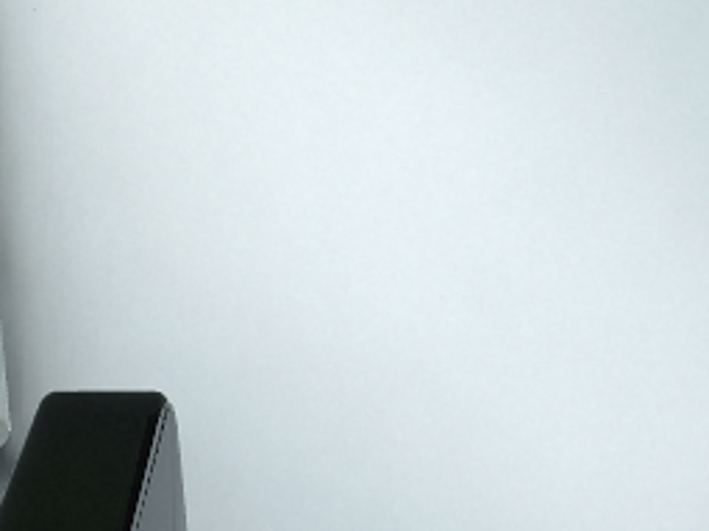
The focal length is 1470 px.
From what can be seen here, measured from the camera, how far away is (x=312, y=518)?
0.154m

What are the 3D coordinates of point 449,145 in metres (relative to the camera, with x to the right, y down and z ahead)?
(0.011, -0.014, 0.171)

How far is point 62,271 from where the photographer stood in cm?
16.6

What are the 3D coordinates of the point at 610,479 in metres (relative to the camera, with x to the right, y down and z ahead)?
(0.027, 0.022, 0.154)

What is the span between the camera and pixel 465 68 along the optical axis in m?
0.176

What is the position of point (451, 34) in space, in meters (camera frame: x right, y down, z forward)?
(0.012, -0.028, 0.178)

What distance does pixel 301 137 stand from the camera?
0.566 feet

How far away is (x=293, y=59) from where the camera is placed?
177 millimetres

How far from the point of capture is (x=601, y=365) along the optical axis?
0.160 meters

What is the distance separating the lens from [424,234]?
6.57 inches

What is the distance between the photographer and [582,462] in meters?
0.155

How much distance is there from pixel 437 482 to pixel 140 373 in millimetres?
34

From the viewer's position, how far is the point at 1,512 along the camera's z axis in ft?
0.243
